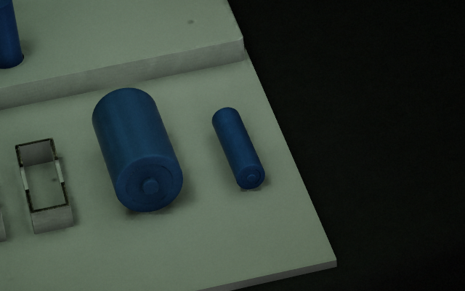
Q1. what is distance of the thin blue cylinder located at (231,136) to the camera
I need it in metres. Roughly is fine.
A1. 0.90 m

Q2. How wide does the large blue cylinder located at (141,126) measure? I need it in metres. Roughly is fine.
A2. 0.03 m

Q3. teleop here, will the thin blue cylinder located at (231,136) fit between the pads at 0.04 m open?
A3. yes

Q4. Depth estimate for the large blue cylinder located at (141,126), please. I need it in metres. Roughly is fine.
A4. 0.88 m

